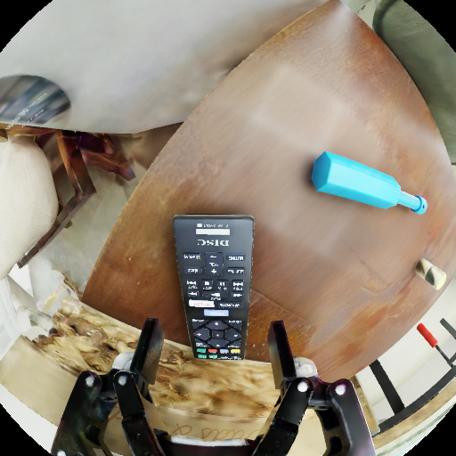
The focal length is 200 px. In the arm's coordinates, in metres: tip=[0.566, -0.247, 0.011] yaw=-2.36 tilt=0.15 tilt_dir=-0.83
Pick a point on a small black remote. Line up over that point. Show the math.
Small black remote: at (217, 313)
Going straight down, the gripper lands at: (215, 310)
Gap right in the image: about 0.002 m
Gap up in the image: about -0.002 m
Image right, in the arm's axes = (cos(yaw), sin(yaw)) = (cos(-2.36), sin(-2.36)) = (-0.710, -0.704)
Image up, in the arm's axes = (-sin(yaw), cos(yaw)) = (0.704, -0.710)
Move = gap right * image right + gap up * image up = 0.002 * (-0.710, -0.704) + (-0.002) * (0.704, -0.710) = (-0.003, 0.000) m
Target = tip + move = (0.566, -0.247) + (-0.003, 0.000) = (0.563, -0.247) m
Distance to move = sqrt((-0.003)^2 + 0.000^2) = 0.003 m
Lined up to begin with (within 0.02 m)? 0.003 < 0.02, so yes
